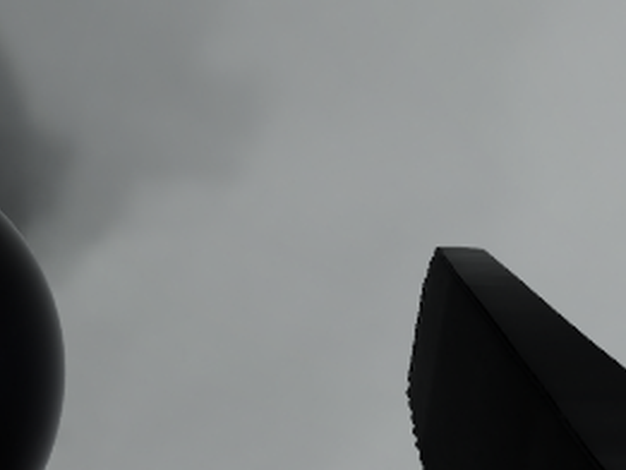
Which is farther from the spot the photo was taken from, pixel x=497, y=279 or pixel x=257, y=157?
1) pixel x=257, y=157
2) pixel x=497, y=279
1)
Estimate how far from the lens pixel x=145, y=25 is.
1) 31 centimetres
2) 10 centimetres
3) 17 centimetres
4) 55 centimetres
1)
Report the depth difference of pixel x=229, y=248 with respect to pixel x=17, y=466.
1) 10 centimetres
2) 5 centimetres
1)
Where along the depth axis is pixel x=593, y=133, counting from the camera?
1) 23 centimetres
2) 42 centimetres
2)
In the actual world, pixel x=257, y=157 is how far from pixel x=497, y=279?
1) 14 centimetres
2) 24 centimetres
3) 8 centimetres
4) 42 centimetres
2)
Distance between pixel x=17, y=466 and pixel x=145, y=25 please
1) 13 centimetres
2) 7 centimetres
1)
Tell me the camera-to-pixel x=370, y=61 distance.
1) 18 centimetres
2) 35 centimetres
2)
